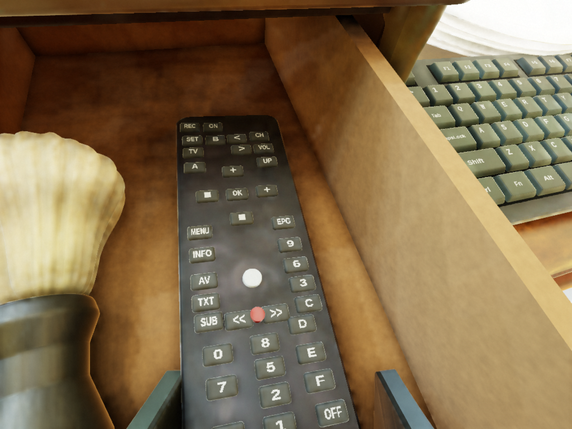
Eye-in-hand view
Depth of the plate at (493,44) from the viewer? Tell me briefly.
In camera coordinates, the plate at (493,44) has a depth of 232 mm.
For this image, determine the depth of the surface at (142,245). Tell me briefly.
The surface at (142,245) sits 129 mm from the camera.
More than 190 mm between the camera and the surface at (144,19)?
no
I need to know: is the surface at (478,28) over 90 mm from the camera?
yes
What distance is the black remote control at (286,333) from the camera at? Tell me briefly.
From the viewpoint of this photo, the black remote control at (286,333) is 93 mm away.
